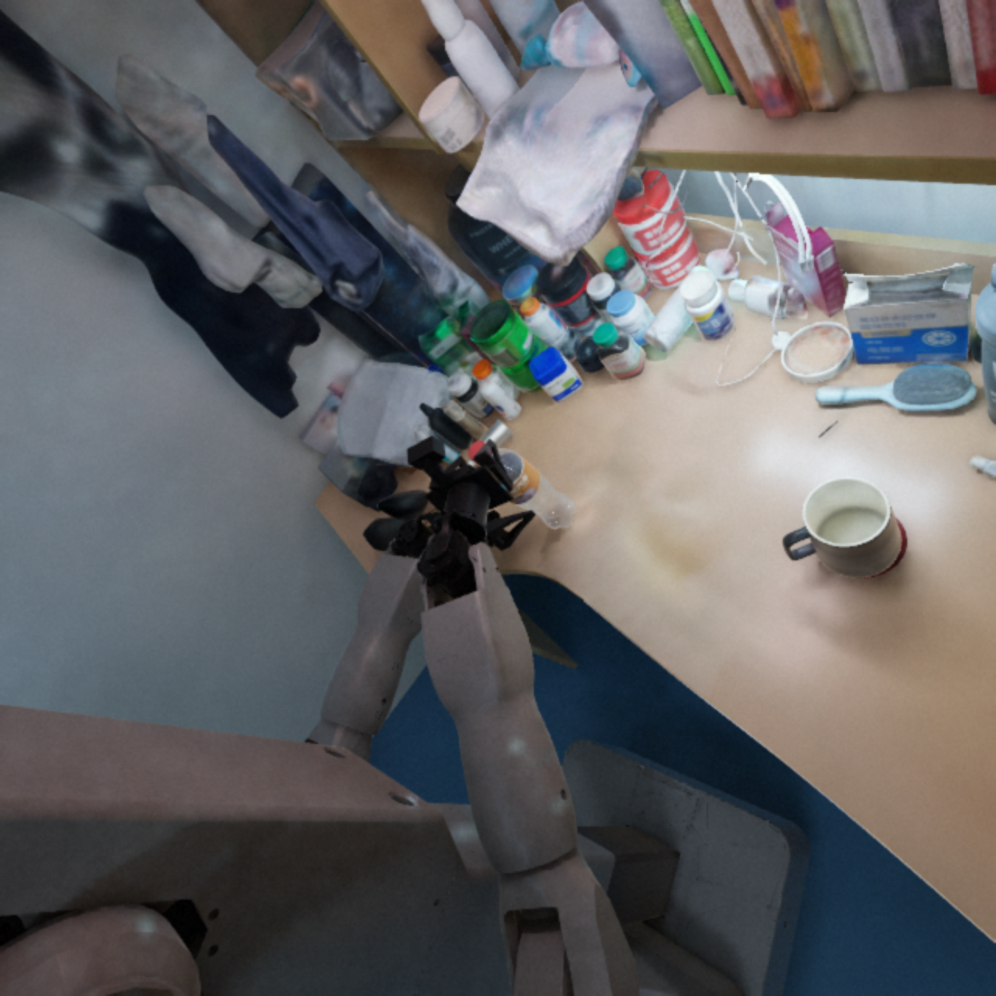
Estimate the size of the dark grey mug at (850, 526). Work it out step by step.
Physical size ≈ 11.5 cm
Edges: (803, 511), (900, 542)
Size in the image = √((900 - 803)² + (542 - 511)²) = 102 px
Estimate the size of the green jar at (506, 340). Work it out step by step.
Physical size ≈ 12.6 cm
Edges: (480, 310), (524, 361)
Size in the image = √((524 - 480)² + (361 - 310)²) = 67 px
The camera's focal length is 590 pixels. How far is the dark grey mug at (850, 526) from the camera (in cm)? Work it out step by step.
Depth = focal length × physical size / size in the image = 590 × 11.5 / 102 = 66.5 cm
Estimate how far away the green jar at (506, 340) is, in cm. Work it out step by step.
Depth = focal length × physical size / size in the image = 590 × 12.6 / 67 = 111.0 cm
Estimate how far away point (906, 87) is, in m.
0.407
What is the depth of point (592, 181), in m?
0.585
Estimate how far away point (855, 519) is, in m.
0.751
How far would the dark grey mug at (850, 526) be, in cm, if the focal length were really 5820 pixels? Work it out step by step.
Depth = focal length × physical size / size in the image = 5820 × 11.5 / 102 = 656.2 cm
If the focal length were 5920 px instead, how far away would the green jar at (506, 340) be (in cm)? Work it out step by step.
Depth = focal length × physical size / size in the image = 5920 × 12.6 / 67 = 1113.3 cm
